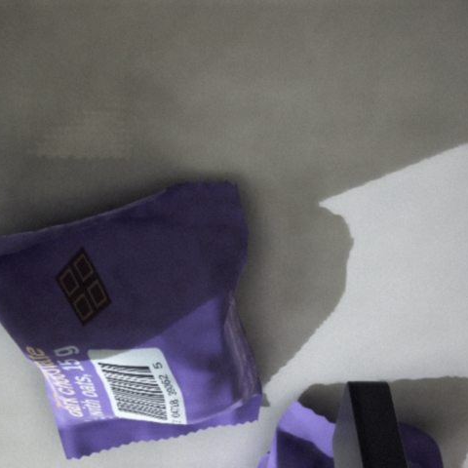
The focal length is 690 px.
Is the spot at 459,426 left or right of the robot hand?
Right.
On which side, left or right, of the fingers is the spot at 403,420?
Right.
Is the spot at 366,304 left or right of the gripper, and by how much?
Right by 4.4 centimeters.
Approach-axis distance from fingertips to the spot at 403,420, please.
2.1 centimeters.
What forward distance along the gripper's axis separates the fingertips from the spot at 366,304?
2.1 centimeters.
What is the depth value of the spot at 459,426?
17.8 centimeters.
